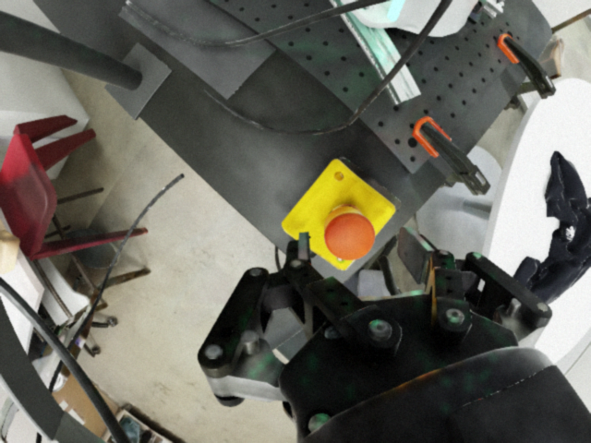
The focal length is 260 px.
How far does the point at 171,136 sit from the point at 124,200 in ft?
3.688

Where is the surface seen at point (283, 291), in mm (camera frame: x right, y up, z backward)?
(-5, -31, -113)

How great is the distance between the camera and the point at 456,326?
0.063 m

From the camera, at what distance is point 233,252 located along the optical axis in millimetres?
1158

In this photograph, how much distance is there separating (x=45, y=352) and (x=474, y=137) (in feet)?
4.985

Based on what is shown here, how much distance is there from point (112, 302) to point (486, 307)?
173.6 centimetres

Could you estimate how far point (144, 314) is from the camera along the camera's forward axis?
4.127 feet

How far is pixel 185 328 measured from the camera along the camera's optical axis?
4.146ft

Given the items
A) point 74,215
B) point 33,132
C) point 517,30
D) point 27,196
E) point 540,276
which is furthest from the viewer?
point 74,215

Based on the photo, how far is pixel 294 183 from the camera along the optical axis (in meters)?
0.271

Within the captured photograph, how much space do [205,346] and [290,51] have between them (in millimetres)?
269

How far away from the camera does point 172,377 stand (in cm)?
136.7

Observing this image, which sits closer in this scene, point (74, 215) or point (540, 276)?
point (540, 276)

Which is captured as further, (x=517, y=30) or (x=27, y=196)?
(x=27, y=196)

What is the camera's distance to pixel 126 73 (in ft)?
0.690

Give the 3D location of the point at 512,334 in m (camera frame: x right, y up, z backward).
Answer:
(0.075, -0.039, -0.062)

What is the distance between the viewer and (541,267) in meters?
0.385
